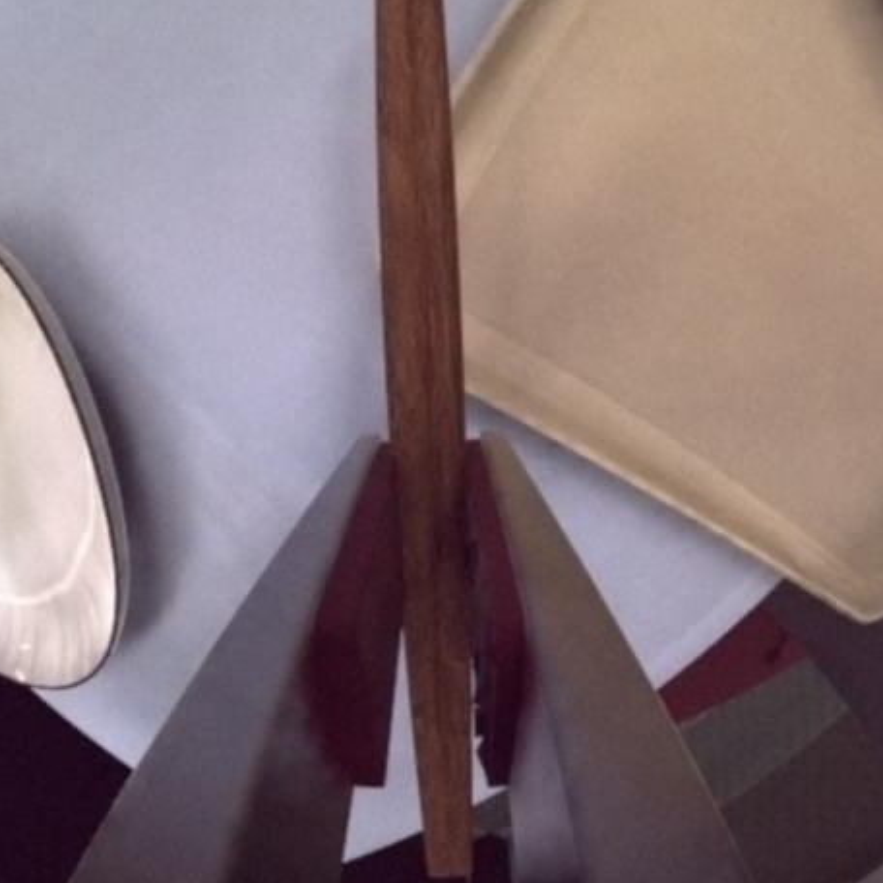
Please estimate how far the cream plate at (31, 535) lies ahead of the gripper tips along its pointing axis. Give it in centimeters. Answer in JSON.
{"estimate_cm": 5.6}
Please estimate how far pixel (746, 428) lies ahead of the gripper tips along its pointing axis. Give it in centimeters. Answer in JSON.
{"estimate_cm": 6.0}
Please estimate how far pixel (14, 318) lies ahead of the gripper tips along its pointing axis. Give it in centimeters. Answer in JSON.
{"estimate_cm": 5.4}
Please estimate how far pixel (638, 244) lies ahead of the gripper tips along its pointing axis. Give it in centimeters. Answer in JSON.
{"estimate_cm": 6.1}
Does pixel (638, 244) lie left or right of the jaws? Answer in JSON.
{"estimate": "right"}
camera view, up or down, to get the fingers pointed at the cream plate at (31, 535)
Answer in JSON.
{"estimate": "down"}
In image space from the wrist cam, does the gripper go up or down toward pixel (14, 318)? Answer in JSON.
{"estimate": "up"}
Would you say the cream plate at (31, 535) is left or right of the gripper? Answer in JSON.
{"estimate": "left"}
